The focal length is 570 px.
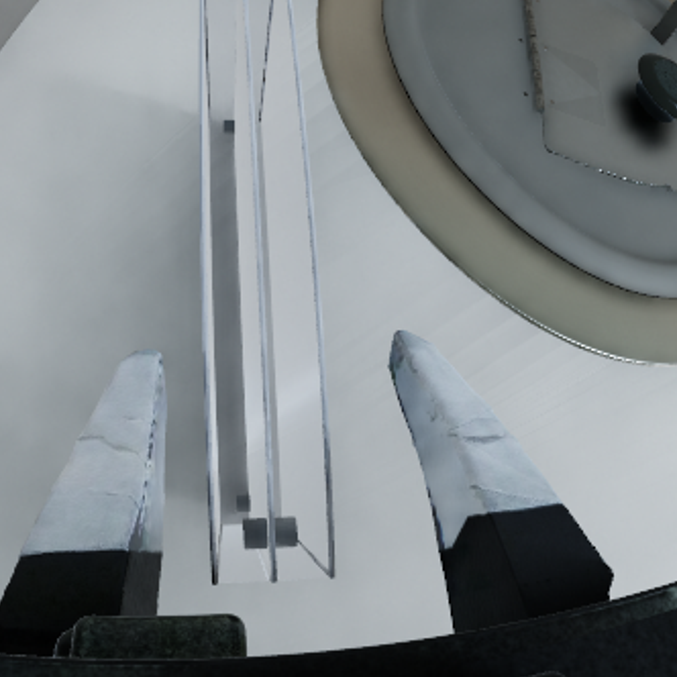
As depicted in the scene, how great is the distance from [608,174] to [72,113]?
24.6 cm

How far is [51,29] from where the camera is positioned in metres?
0.222

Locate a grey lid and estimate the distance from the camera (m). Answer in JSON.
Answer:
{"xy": [472, 9], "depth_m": 0.261}

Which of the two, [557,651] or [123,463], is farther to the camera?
[123,463]

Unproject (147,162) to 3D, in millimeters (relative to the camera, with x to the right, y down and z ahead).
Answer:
(-75, -72, 215)

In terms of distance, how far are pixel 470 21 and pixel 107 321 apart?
227mm

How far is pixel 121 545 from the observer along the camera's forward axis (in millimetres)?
65

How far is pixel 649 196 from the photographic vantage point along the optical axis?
0.255m

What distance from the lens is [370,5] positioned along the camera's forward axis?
0.249 m

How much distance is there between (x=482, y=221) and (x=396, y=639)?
168 mm

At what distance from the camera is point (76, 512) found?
0.069 meters

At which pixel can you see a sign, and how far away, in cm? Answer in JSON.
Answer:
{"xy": [239, 125], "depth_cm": 11.2}

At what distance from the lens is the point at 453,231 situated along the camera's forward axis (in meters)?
0.230

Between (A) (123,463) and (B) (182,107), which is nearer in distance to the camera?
(A) (123,463)

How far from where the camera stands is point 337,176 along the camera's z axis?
0.228 metres

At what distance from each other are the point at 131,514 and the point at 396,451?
14.8 cm

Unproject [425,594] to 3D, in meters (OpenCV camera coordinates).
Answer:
(0.035, 0.094, 0.198)

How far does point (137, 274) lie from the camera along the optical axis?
0.669ft
